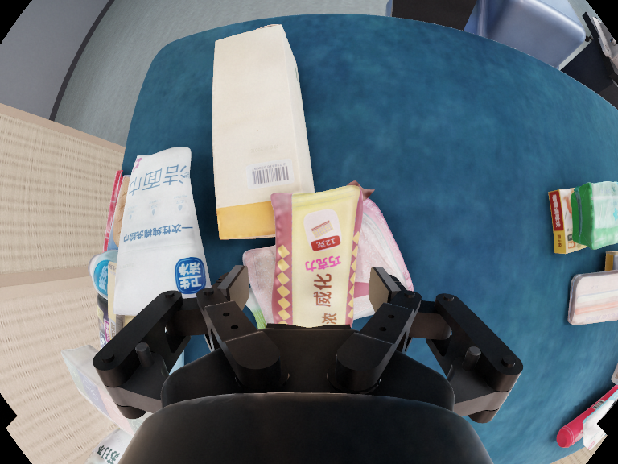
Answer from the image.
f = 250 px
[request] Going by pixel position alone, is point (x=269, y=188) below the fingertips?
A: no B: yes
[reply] A
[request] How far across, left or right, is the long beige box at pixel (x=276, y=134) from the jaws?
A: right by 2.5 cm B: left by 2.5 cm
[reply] B
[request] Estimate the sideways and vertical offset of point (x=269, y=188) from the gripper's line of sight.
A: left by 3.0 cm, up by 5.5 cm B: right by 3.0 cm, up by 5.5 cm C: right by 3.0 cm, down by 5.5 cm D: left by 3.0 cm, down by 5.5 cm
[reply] A
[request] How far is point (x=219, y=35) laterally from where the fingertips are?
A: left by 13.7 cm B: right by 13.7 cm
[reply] A
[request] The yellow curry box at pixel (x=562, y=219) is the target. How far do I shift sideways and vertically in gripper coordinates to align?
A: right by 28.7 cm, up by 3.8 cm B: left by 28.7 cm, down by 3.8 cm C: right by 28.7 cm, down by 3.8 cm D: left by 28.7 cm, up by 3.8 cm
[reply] A
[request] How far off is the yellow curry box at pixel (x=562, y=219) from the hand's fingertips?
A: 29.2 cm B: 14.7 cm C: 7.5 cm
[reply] A
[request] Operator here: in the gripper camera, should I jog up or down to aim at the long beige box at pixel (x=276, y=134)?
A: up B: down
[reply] A
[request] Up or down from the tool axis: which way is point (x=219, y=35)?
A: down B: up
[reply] B
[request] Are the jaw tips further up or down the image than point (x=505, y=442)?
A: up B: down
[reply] A
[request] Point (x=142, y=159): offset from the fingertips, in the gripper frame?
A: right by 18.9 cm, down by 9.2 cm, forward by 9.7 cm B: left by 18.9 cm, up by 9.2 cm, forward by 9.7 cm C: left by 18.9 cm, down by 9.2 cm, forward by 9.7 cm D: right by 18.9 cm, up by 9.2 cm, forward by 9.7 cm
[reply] B
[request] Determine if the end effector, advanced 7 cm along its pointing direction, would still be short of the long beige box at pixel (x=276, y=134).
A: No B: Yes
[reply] A
